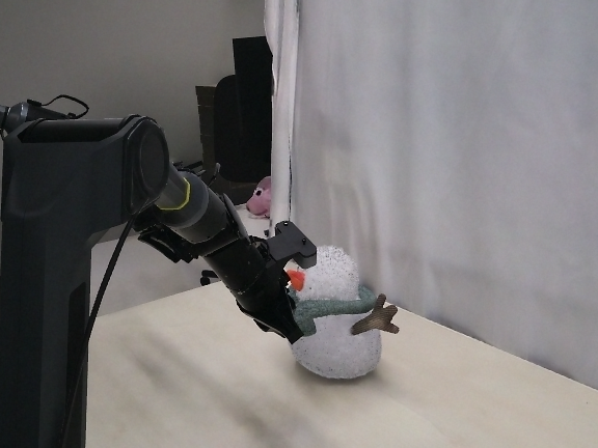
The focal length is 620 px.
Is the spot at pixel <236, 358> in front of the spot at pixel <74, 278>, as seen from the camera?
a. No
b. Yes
a
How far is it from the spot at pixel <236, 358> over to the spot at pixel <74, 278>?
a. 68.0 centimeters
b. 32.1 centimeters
a
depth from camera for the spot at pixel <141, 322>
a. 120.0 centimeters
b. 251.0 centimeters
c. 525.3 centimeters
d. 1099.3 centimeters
a
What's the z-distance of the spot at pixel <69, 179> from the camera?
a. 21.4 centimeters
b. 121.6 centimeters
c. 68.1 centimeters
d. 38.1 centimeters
d
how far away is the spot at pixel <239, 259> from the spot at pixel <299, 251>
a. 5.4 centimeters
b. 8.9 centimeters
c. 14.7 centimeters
b
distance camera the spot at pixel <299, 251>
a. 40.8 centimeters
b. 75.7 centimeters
b
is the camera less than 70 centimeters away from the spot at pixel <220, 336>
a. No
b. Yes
a
